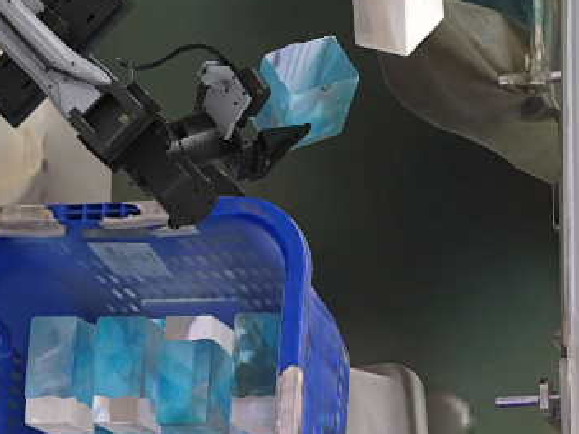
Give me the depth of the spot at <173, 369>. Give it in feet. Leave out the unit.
8.9
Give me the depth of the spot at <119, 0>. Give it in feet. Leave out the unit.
8.8
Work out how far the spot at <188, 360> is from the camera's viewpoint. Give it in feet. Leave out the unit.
8.8
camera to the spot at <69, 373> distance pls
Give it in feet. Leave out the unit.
9.0
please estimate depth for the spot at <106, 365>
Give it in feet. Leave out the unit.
8.9
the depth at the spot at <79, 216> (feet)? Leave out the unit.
8.5
